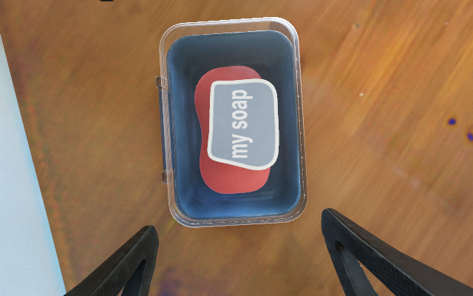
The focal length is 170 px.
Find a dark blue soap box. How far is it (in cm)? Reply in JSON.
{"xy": [217, 83], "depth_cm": 9.5}
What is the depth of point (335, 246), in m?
0.086
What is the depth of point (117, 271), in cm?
6.3
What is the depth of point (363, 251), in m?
0.067
